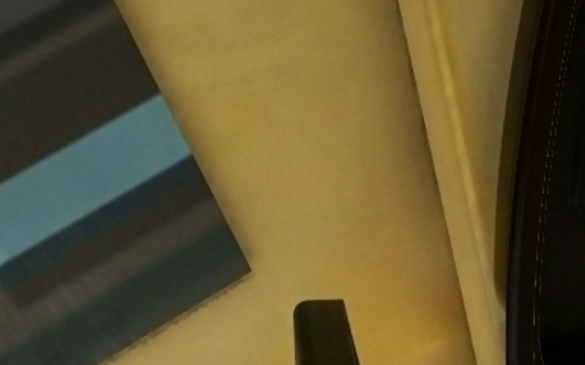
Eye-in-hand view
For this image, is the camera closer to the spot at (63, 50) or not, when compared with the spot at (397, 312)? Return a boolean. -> True
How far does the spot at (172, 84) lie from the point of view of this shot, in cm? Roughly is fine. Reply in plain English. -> The spot at (172, 84) is at a depth of 30 cm.
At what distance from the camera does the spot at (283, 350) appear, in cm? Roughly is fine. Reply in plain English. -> The spot at (283, 350) has a depth from the camera of 34 cm.
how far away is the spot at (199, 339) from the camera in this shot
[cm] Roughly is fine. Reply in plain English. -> The distance between the lens and the spot at (199, 339) is 33 cm.
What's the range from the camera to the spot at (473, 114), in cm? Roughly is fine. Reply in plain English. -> Along the camera's viewing axis, the spot at (473, 114) is 30 cm out.
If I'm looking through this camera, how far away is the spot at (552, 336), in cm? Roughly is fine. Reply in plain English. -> In camera coordinates, the spot at (552, 336) has a depth of 32 cm.
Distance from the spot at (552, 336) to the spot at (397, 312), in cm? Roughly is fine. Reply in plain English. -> The distance separating the spot at (397, 312) and the spot at (552, 336) is roughly 5 cm.
